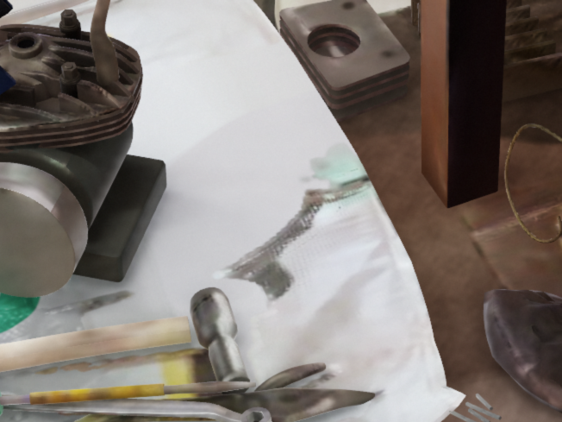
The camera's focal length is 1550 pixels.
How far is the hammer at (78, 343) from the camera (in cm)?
114.8
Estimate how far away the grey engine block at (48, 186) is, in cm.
111.9
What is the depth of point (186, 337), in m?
1.13
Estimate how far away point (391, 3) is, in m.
1.81
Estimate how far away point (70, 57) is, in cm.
111.8
